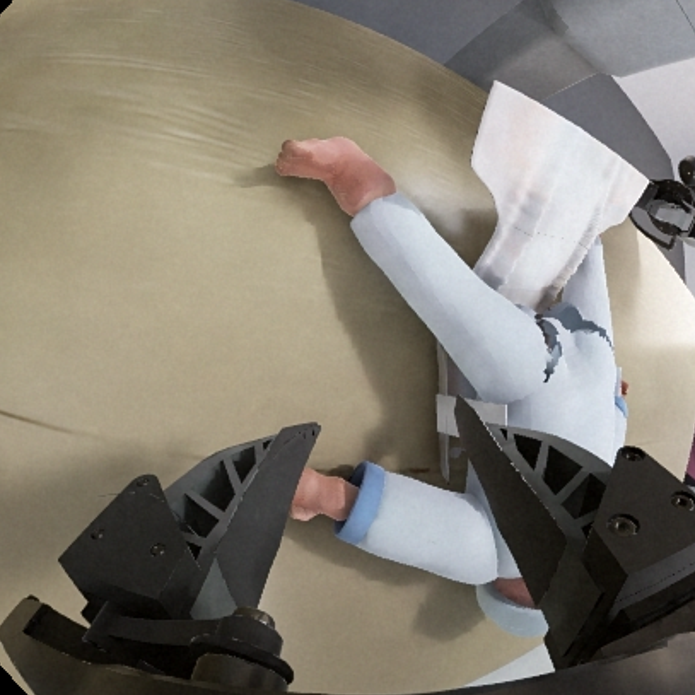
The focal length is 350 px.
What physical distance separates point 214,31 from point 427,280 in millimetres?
283

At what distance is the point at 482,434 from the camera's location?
0.308 ft

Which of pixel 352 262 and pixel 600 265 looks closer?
pixel 352 262

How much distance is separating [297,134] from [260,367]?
177mm

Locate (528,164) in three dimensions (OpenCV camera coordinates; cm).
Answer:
(11.8, -12.2, 18.4)

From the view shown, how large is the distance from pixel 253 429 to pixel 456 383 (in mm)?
171

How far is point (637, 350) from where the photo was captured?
43.9cm

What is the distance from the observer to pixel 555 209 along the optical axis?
21.4 cm

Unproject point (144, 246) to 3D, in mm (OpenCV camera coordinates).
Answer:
(-136, -65, 196)

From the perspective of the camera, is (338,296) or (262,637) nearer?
(262,637)

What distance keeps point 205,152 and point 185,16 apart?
0.523 ft

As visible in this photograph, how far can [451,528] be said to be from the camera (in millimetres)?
217

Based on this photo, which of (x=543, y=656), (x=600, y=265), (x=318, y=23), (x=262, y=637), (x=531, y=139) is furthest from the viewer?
(x=543, y=656)

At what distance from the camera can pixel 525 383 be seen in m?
0.206

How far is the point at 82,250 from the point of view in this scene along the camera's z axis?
0.588 feet

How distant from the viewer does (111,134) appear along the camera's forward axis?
0.177 metres

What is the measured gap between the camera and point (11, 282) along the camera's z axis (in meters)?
0.158
